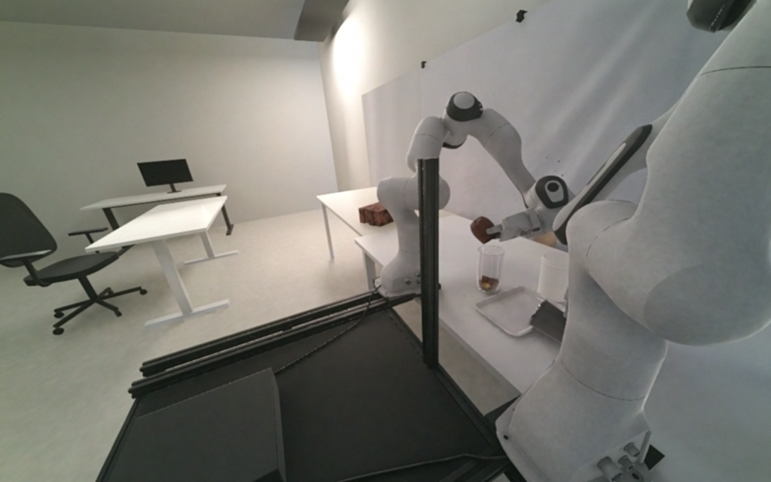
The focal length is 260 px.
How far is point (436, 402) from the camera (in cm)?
57.6
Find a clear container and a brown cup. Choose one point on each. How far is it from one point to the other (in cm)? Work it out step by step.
Clear container: pixel (495, 263), depth ≈ 85.4 cm
Brown cup: pixel (482, 222), depth ≈ 85.8 cm
Offset in the image plane ≈ 14.1 cm
Depth offset = 85.8 - 85.4 = 0.4 cm
Total distance = sqrt(offset in the image plane^2 + depth offset^2) = sqrt(14.1^2 + 0.4^2) = 14.1 cm
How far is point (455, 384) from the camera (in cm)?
62.0
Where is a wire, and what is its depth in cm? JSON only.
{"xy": [464, 456], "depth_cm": 45.5}
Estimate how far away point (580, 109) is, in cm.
102.9
